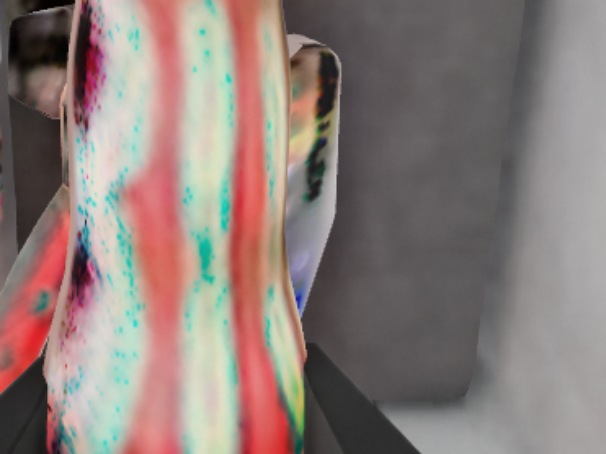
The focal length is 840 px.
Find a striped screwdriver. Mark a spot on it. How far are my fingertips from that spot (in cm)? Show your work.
Where the fingertips would meet: at (176, 384), depth ≈ 11.3 cm
Striped screwdriver: at (178, 84), depth ≈ 8.4 cm
Ahead = object depth - fingertip depth = 8.4 - 11.3 = -2.9 cm
Right of the fingertips ≈ 0.1 cm
Down from the fingertips ≈ -3.9 cm
Straight-line distance = √(ahead² + right² + down²) = √((-2.9)² + 0.1² + (-3.9)²) = 4.9 cm
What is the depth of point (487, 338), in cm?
18.4
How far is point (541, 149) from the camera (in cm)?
15.8
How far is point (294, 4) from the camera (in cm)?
15.8
